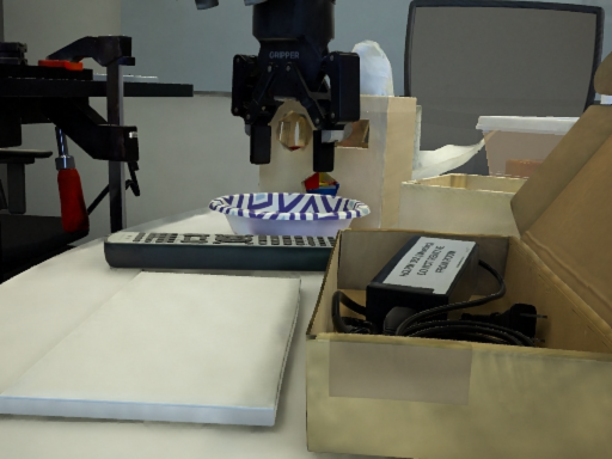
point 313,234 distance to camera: 66.4 cm
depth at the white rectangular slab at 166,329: 41.0 cm
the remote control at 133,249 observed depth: 57.6 cm
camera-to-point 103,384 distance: 32.9 cm
